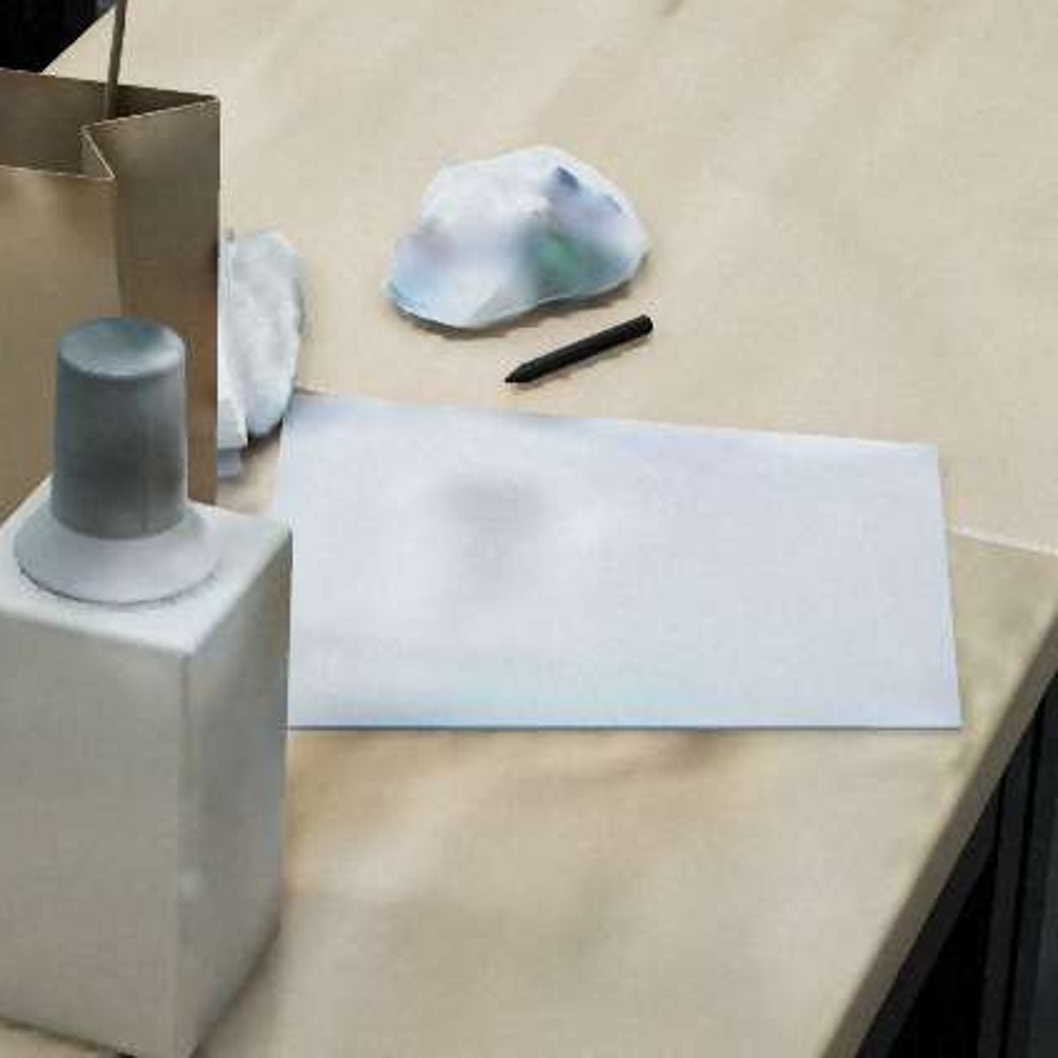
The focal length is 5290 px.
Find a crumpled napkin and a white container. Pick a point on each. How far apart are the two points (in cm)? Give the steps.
Crumpled napkin: pixel (498, 228), depth: about 239.5 cm
White container: pixel (103, 594), depth: about 181.1 cm
Gap in the image plane: about 20.7 cm
Depth gap = 239.5 - 181.1 = 58.4 cm
Total distance = sqrt(gap in the image plane^2 + depth gap^2) = sqrt(20.7^2 + 58.4^2) = 62.0 cm
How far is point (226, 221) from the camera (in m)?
2.47
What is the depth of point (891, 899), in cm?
198.0
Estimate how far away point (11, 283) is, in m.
1.93
